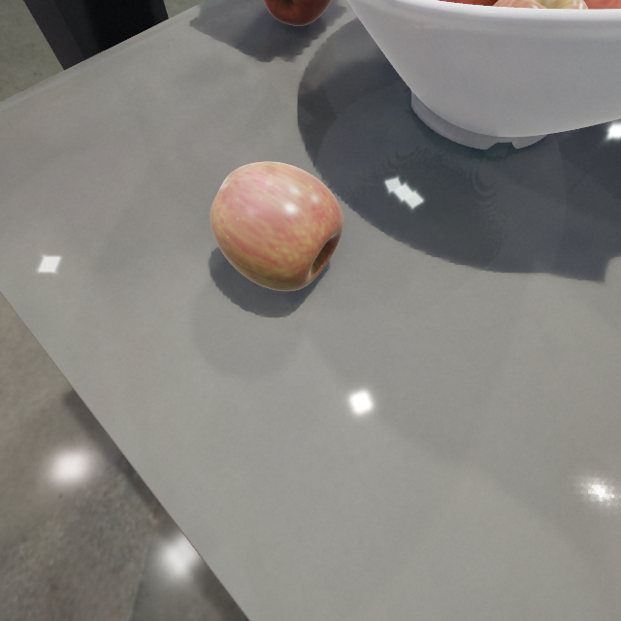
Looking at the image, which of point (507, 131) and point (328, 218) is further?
point (507, 131)

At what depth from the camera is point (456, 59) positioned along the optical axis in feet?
0.63

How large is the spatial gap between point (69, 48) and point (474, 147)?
1.872 ft

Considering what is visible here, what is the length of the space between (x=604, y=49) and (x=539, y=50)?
0.080 ft

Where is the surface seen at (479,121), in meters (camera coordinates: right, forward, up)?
(0.116, 0.256, 0.129)

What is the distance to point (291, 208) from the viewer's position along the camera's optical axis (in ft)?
0.64

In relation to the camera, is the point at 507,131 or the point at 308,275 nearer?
the point at 308,275

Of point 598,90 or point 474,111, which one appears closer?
point 598,90

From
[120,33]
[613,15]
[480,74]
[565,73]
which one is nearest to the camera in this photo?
[613,15]

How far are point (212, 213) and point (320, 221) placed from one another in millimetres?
65

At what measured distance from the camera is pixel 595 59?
6.34 inches

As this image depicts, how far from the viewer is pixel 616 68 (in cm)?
16.4

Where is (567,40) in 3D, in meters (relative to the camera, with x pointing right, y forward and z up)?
(0.106, 0.155, 0.111)

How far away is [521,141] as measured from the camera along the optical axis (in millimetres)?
309

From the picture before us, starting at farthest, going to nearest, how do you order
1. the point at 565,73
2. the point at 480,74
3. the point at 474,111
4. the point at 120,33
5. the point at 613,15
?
the point at 120,33, the point at 474,111, the point at 480,74, the point at 565,73, the point at 613,15

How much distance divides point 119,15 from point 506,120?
0.54 metres

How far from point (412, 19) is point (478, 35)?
0.114 ft

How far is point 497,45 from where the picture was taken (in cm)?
17.0

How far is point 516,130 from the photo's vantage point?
0.840 ft

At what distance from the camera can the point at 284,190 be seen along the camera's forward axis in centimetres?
19.8

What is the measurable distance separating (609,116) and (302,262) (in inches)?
7.75

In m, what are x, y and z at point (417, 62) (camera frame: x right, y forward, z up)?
(0.062, 0.217, 0.144)

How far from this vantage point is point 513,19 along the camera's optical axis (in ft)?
0.51
